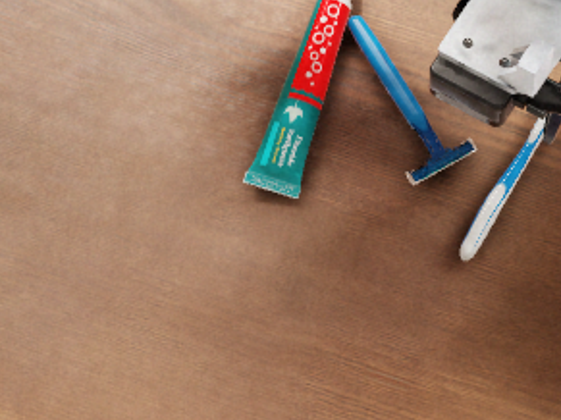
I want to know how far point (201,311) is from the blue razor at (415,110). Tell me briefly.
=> Roughly 172 mm in a straight line.
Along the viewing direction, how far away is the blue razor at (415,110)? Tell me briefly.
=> Maybe 954 mm.
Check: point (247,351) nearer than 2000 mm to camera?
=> yes
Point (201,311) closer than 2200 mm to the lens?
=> yes
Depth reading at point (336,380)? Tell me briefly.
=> Close to 929 mm.
